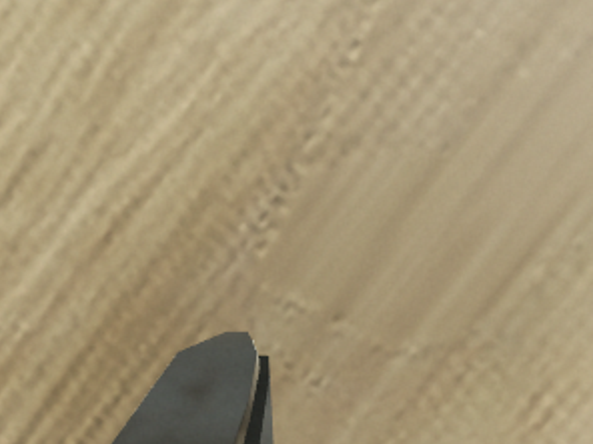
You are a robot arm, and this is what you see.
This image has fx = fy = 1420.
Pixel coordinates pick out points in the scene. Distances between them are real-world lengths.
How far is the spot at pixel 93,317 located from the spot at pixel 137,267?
They're about 1.4 centimetres apart.
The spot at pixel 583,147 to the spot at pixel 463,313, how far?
Roughly 4.0 centimetres in a straight line.
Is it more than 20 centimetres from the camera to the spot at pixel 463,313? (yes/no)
Yes.
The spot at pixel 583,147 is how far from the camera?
Approximately 26.3 centimetres.
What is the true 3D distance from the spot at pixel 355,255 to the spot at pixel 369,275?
0.5 centimetres
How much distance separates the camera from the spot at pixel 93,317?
Somewhere near 28.3 centimetres.
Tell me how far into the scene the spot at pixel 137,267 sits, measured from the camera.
Around 27.9 centimetres.
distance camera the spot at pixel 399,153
The depth is 26.7 centimetres.
